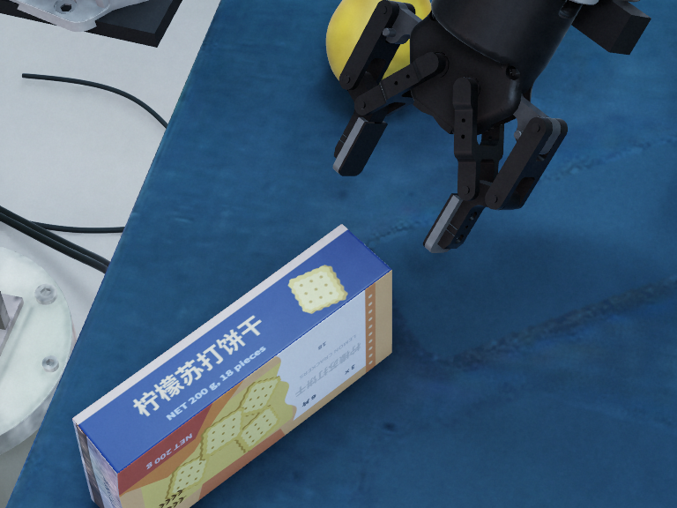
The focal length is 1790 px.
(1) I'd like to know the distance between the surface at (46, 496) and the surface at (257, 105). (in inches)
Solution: 13.1
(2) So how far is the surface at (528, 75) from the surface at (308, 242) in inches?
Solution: 9.7
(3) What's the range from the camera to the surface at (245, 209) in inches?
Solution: 47.5
